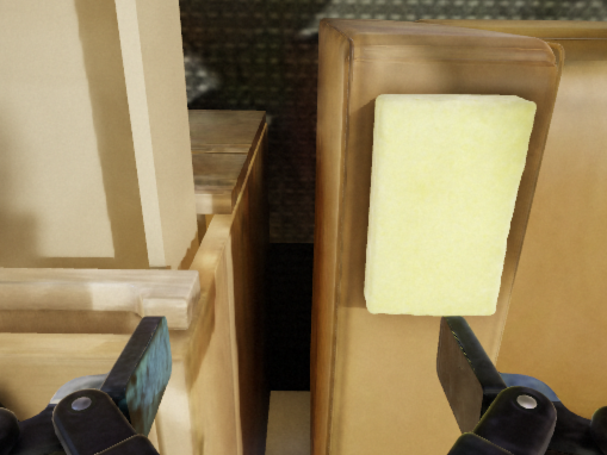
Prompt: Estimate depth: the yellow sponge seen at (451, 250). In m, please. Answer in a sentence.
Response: The yellow sponge seen at (451, 250) is at a depth of 0.240 meters.

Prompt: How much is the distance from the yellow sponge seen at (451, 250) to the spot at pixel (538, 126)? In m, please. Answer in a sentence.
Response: Going straight from the yellow sponge seen at (451, 250) to the spot at pixel (538, 126) covers 0.074 meters.

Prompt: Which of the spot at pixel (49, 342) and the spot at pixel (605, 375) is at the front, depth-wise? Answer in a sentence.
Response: When the spot at pixel (49, 342) and the spot at pixel (605, 375) are compared by distance to the camera, the closer is the spot at pixel (49, 342).

